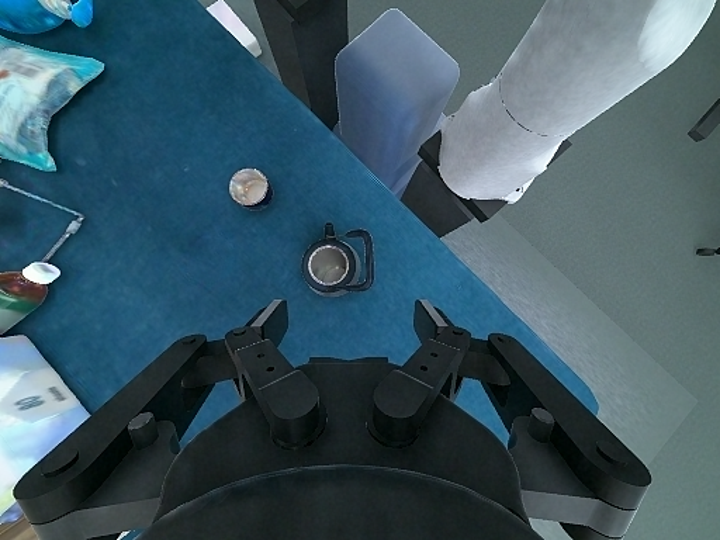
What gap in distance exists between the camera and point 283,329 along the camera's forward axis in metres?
0.138

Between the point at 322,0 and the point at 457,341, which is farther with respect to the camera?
the point at 322,0

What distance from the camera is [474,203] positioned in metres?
0.371

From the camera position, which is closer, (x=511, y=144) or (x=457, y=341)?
(x=457, y=341)

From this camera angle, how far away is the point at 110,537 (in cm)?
5.3

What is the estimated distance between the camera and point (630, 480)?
0.154 ft

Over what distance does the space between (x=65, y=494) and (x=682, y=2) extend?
1.141 ft

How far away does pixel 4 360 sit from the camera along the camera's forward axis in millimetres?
317

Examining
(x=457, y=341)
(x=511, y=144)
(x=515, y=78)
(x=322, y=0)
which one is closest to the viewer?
(x=457, y=341)

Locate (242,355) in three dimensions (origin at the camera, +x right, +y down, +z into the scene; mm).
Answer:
(-41, 30, 78)

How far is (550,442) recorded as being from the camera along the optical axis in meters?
0.062

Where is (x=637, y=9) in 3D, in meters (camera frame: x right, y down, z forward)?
(0.172, -0.162, 0.136)

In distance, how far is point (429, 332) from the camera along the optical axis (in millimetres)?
118

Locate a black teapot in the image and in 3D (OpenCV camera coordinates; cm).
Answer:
(339,274), at (-3.5, 0.8, 37.3)

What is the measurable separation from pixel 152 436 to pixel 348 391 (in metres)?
0.054

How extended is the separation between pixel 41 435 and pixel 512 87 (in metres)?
0.717

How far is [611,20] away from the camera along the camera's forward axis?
14.7cm

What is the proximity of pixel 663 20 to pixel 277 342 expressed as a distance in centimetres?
31.3

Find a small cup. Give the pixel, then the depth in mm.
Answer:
(246,191), 380 mm
